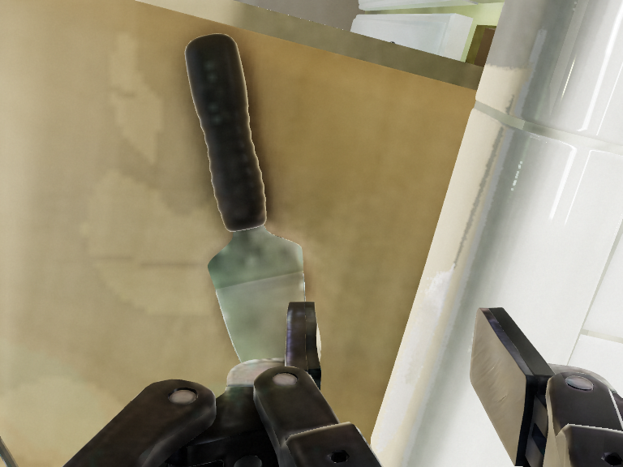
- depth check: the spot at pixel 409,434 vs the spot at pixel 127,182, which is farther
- Probably the spot at pixel 127,182.
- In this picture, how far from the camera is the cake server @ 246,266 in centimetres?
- The cake server @ 246,266 sits about 39.4 cm away.
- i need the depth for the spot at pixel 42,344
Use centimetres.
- I'd estimate 41.4 cm.
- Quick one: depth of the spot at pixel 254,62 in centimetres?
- Its depth is about 36.3 cm.
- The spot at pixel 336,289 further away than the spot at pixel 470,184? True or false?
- true
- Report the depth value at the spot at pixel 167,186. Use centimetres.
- Its depth is about 38.4 cm.
